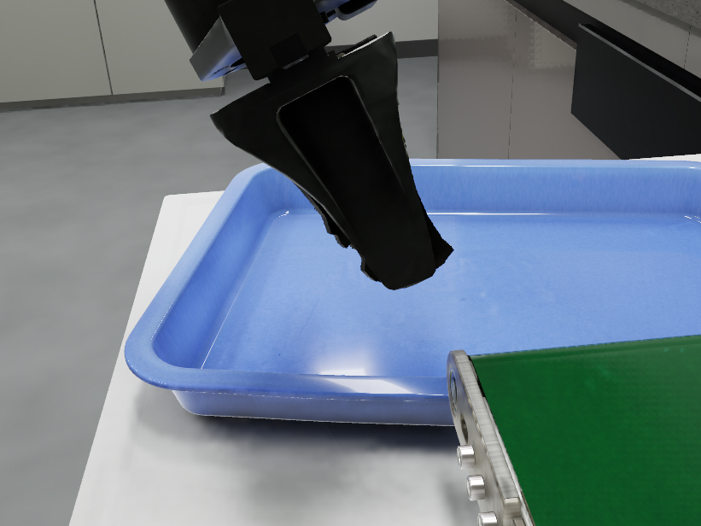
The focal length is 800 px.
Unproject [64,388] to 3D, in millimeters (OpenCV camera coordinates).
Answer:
(-583, 255, 1642)

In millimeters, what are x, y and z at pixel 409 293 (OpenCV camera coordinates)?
(32, 17, 440)

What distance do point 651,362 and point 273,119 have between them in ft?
0.48

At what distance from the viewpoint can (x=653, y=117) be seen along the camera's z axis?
33.76 inches

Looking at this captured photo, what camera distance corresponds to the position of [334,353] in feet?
1.29

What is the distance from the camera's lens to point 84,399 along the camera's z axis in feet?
5.27

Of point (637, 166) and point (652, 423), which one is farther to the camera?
point (637, 166)

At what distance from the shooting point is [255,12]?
176 mm

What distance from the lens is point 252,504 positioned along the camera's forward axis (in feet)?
1.02

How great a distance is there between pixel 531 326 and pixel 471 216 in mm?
134

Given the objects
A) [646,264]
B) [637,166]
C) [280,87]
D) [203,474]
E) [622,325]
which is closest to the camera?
[280,87]

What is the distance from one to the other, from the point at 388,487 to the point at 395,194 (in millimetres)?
137

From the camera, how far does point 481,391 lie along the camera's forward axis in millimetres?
263

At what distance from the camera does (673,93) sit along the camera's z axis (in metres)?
0.81

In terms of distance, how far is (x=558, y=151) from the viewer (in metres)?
1.18

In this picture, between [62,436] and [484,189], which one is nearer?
[484,189]

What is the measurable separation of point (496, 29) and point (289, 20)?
54.39 inches
